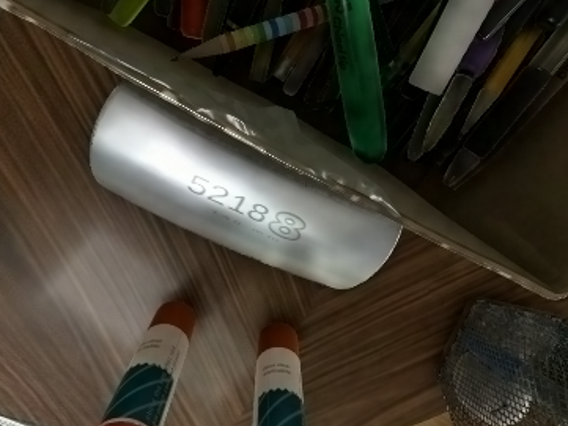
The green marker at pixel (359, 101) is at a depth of 0.15 meters.
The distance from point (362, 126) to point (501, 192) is 0.06 meters.
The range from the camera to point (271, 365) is 0.21 meters.
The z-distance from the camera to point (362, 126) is 0.16 meters.
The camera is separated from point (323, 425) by 0.28 meters.
